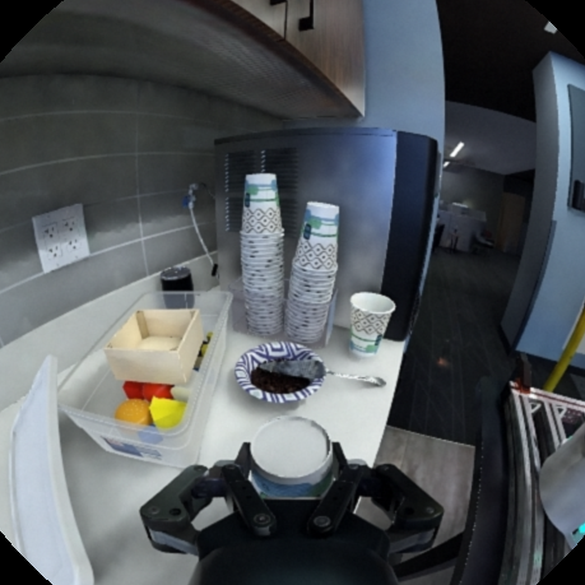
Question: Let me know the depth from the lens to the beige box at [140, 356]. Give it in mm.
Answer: The beige box at [140, 356] sits about 319 mm away.

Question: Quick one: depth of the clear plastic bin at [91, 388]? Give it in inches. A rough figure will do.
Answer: It's roughly 11 in from the lens.

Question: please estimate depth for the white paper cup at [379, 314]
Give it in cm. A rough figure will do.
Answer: The depth is 43 cm.

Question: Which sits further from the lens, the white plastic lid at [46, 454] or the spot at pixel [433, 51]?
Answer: I'd go with the spot at pixel [433, 51].

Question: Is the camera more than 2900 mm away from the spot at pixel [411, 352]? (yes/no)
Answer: no

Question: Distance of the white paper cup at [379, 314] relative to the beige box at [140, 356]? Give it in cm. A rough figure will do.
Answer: Approximately 39 cm.

